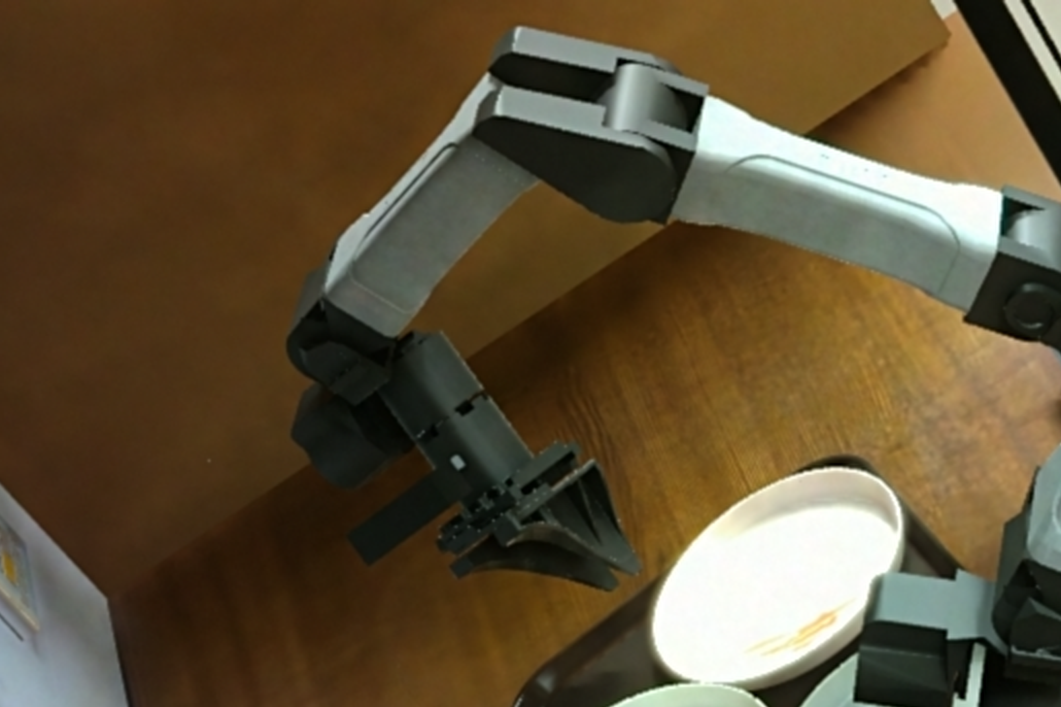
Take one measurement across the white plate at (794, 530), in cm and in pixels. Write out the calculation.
Real span ≈ 18.4 cm
Edges: (669, 666), (893, 498)
Span in pixels = √((893 - 669)² + (666 - 498)²) = 280 px
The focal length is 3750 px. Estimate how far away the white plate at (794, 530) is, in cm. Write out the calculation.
Depth = focal length × real span / span in pixels = 3750 × 18.4 / 280 = 246.4 cm
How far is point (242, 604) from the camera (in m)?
2.81
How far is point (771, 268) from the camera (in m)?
2.76
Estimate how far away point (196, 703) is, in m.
2.75
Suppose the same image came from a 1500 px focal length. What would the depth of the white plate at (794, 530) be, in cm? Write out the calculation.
Depth = focal length × real span / span in pixels = 1500 × 18.4 / 280 = 98.6 cm
